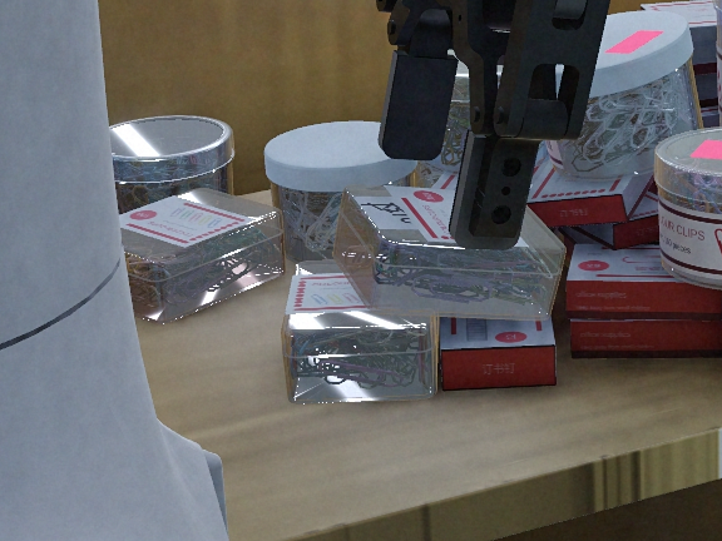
Q: Give me the range from the camera to the clear clip box at (x=520, y=297). Use cm.
A: 65.4 centimeters.
Q: Tell me if the spot at pixel (x=574, y=10) is beyond 30 centimeters from the camera.
A: Yes.
Q: I need to know which of the spot at pixel (x=688, y=529) and the spot at pixel (x=617, y=271) is farther from the camera.
A: The spot at pixel (x=688, y=529).
Q: I'd like the distance from the camera to the spot at pixel (x=26, y=88). Use cm.
A: 31.9 centimeters.
Q: How far into the scene is the spot at pixel (x=198, y=217), counting from the camera (cm)?
A: 75.7 centimeters.
Q: Could you estimate how far the spot at pixel (x=281, y=129) is from the camera (cm)?
A: 86.6 centimeters.
Q: How much distance separates the camera from the spot at pixel (x=423, y=85) (cm)?
A: 68.1 centimeters.
